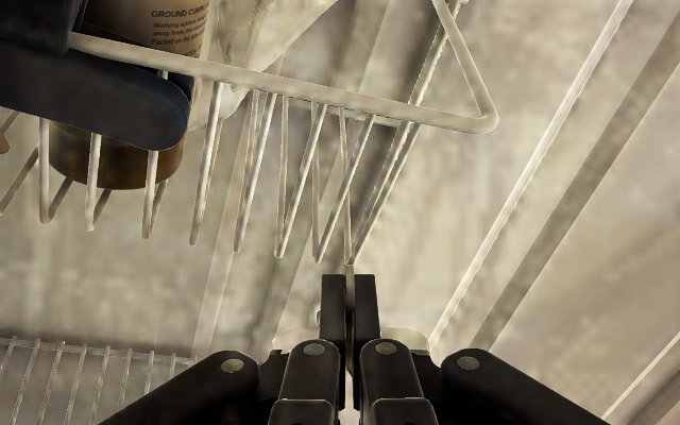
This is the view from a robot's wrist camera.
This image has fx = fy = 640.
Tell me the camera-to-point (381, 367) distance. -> about 0.143 metres
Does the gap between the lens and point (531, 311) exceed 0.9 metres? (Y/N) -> N
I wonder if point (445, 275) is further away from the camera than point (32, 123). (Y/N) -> Y
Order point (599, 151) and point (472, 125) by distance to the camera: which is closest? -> point (472, 125)
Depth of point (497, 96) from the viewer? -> about 0.309 metres
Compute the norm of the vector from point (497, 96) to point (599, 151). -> about 0.076 metres
